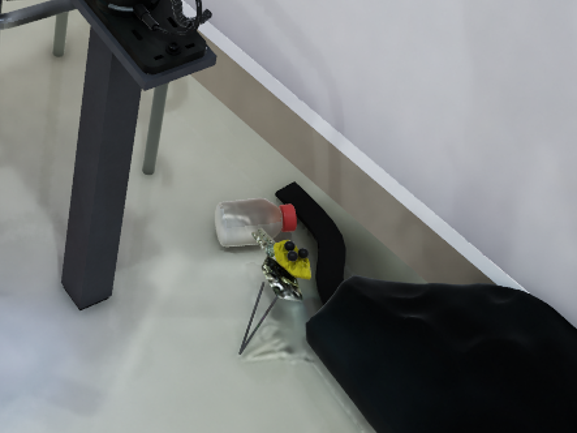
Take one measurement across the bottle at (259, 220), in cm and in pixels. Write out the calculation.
Real size ~ 9.6 cm
Endpoints: (215, 224), (296, 217)
Size in the image = sqrt((296 - 215)**2 + (224 - 217)**2) = 81 px
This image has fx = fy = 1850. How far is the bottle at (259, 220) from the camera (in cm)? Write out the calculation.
Depth = focal length * real size / size in the image = 1850 * 9.6 / 81 = 219.3 cm
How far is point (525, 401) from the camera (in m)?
1.908
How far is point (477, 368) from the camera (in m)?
1.933
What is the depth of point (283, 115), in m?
2.255
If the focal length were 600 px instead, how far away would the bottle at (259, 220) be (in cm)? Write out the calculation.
Depth = focal length * real size / size in the image = 600 * 9.6 / 81 = 71.1 cm
